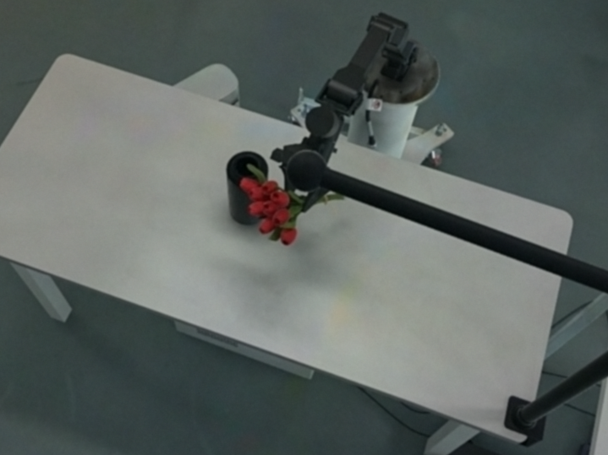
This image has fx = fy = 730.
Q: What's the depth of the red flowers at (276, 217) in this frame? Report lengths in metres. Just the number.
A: 1.41
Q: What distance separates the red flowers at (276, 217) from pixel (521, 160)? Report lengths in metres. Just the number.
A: 1.64
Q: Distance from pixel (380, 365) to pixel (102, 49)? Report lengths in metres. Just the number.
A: 1.91
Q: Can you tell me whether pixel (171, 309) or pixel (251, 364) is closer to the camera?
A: pixel (171, 309)
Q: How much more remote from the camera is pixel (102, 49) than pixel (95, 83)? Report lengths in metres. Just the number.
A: 0.99
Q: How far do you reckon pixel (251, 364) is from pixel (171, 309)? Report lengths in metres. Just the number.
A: 0.78
